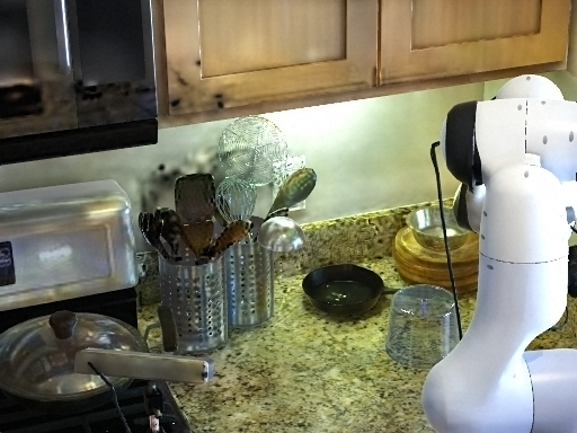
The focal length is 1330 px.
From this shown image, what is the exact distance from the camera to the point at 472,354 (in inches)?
65.74

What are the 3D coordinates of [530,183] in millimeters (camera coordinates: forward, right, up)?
(1609, 292, 40)

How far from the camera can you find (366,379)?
234.3 cm

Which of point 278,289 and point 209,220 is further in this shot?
point 278,289

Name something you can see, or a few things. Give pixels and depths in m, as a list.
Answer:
- stove grate (112, 414): 2.209 m
- round wire skimmer (257, 118): 2.507 m
- small black frying pan (358, 292): 2.610 m
- large pan (62, 405): 2.138 m
- wooden dishware (399, 258): 2.621 m

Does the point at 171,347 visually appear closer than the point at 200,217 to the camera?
Yes

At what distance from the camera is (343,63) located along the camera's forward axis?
2.182 metres

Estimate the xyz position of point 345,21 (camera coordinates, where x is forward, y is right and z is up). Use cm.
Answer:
(215.7, 9.2, 31.5)

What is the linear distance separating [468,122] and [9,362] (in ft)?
3.019

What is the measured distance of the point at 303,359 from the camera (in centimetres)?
240.5

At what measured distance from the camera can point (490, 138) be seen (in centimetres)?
166.9

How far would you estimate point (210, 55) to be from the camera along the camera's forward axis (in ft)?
6.895

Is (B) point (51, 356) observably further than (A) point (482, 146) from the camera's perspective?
Yes

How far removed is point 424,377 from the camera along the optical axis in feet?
7.699

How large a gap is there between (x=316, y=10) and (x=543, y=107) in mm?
570

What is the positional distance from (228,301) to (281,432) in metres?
0.355

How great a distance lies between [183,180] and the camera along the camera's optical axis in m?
2.389

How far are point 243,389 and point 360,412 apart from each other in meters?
0.211
